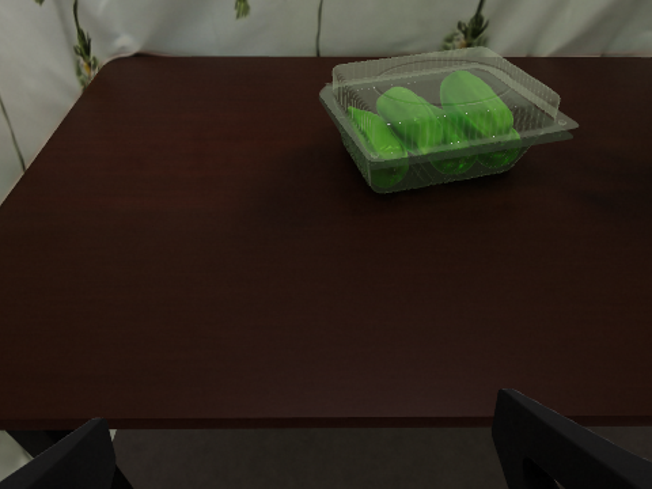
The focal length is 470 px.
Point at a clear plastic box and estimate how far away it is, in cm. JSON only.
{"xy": [379, 116], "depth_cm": 43.0}
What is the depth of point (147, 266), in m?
0.42
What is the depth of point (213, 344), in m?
0.36
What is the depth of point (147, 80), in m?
0.69
